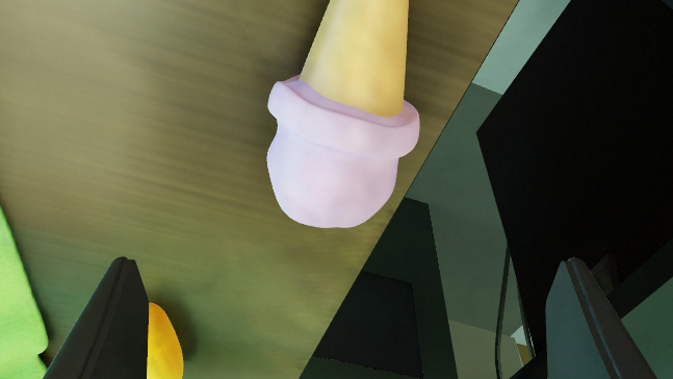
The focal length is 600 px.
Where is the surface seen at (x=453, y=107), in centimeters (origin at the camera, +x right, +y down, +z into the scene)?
(3.5, -2.5, 18.2)

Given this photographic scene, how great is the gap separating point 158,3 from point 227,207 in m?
0.07

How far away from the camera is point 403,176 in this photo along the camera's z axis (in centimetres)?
20.0

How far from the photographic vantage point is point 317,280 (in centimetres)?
23.6

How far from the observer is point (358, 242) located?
0.22 metres

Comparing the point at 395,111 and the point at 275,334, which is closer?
the point at 395,111

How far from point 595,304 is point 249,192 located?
14.0 cm

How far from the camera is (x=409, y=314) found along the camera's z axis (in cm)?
94.7

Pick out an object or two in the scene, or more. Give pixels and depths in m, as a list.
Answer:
- purple ice cream cone (333,181): 0.150 m

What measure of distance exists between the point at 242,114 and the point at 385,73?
5.6 centimetres

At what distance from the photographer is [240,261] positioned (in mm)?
229

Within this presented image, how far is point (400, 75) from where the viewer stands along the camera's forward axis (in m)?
0.15

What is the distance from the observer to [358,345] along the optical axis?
86.9 centimetres

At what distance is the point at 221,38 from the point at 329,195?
55 mm

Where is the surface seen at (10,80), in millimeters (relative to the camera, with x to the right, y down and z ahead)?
(-95, -32, 176)

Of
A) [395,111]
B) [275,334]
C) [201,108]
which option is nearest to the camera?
[395,111]

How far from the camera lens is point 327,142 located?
0.14m

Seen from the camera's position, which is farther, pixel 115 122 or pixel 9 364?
pixel 9 364
